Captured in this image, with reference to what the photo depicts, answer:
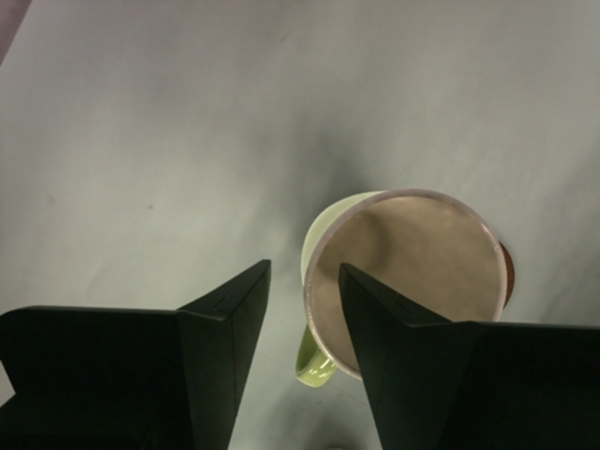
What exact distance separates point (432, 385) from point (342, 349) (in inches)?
2.53

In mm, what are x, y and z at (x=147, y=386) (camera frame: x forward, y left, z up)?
(39, 26, -27)

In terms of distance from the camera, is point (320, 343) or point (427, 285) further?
point (427, 285)

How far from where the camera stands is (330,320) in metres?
0.128

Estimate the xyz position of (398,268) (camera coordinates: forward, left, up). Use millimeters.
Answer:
(171, -71, -32)

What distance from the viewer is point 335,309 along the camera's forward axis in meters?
0.147

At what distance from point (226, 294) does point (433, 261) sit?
0.122 metres

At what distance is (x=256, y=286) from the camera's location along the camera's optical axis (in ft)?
0.260

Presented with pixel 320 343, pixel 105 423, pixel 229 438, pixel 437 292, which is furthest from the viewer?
pixel 437 292

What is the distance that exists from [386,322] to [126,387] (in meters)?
0.059

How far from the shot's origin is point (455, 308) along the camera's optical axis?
4.52 inches

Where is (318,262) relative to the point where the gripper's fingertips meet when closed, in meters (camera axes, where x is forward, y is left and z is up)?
(0.073, -0.012, -0.008)

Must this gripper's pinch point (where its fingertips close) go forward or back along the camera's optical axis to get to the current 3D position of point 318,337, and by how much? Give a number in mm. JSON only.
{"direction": "back", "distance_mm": 17}

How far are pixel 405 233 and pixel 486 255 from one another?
0.064m

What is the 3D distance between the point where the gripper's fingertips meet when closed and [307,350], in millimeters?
70

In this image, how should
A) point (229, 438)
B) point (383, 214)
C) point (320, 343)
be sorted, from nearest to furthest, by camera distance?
point (229, 438) < point (320, 343) < point (383, 214)

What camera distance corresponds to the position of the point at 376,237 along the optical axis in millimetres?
187

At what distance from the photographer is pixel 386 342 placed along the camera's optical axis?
0.065 meters

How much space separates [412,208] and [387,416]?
0.316ft

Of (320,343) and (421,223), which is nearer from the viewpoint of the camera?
(320,343)

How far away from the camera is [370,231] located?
0.186 meters

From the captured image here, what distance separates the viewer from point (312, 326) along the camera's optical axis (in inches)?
3.70

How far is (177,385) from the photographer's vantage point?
0.130ft

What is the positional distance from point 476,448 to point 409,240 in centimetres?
13.0

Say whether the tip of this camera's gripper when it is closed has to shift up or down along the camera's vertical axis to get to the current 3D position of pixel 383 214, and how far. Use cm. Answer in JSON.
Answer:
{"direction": "up", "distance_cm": 3.0}

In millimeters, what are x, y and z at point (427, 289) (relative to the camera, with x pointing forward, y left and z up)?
(138, -75, -38)

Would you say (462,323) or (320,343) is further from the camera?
(320,343)
